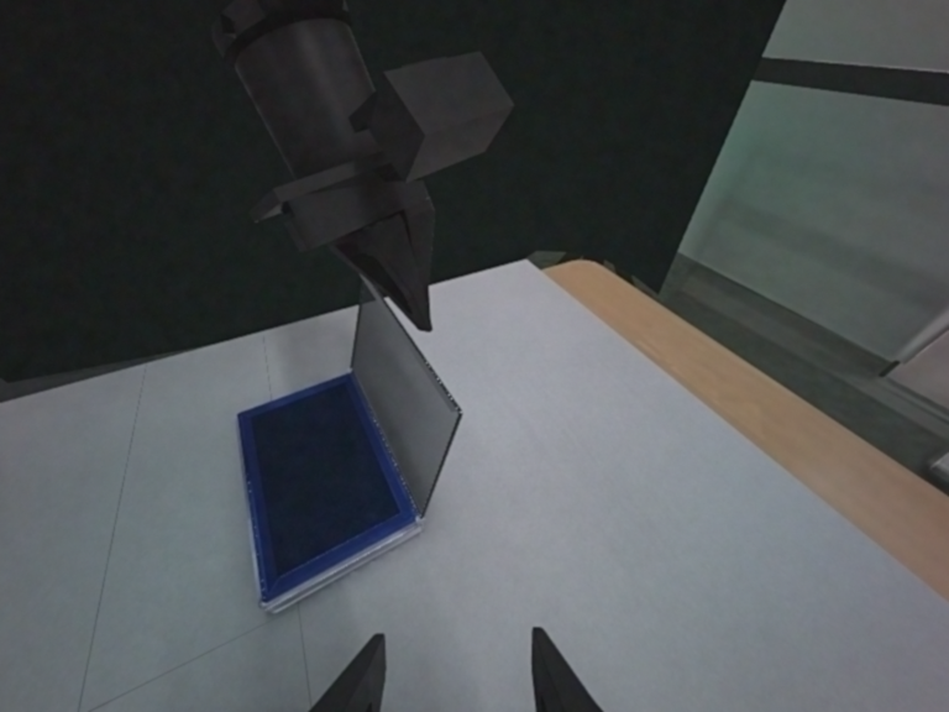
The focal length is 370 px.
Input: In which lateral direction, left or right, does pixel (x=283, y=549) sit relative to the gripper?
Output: Hmm, left.
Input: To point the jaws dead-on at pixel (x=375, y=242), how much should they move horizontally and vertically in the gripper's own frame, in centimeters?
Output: The in-plane displacement from the gripper axis to pixel (x=375, y=242) amounts to 4.4 cm to the left and 13.0 cm up.
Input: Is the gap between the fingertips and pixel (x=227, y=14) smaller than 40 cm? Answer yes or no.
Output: Yes
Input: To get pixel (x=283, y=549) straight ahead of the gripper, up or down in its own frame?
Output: In the end effector's frame, pointing straight at pixel (x=283, y=549) requires the gripper to move down.
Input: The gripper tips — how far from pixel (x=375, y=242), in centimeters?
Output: Something like 16.5 cm.
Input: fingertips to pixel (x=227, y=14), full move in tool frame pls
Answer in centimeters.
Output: It's 9.4 cm to the left, 21.5 cm up and 7.1 cm forward in the gripper's frame.
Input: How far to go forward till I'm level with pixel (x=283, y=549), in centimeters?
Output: 8.5 cm in the pointing direction.
